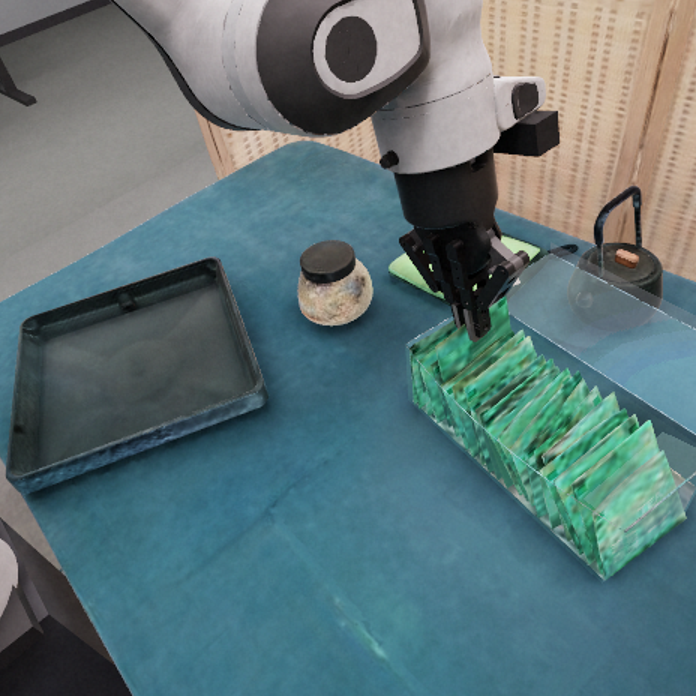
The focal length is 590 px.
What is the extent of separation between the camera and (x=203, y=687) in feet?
1.48

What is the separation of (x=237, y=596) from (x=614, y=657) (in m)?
0.29

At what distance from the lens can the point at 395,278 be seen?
0.77 metres

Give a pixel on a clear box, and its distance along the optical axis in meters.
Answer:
(684, 384), 0.480 meters

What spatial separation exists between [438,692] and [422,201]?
1.178 feet

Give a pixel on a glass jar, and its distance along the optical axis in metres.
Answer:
[323,300], 0.683 metres

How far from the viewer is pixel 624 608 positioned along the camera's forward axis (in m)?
0.46

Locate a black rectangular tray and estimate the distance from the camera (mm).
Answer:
(132,384), 696 mm

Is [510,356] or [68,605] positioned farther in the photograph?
[68,605]

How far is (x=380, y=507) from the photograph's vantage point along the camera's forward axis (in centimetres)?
54.1

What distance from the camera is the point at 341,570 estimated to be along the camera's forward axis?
504 millimetres

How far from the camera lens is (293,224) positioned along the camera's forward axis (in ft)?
2.94

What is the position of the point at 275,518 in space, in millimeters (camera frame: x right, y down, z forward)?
(-69, 159, 548)

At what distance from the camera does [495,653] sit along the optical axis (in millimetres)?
444

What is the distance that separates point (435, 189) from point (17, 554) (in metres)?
0.52

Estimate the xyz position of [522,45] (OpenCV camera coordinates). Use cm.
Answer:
(29.6, -51.6, 101.6)

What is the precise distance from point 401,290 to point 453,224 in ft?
1.02

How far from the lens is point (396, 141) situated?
1.346 feet

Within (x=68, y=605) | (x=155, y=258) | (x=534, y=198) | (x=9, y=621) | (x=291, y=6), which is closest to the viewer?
(x=291, y=6)

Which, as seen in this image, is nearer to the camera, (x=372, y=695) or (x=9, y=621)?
(x=372, y=695)
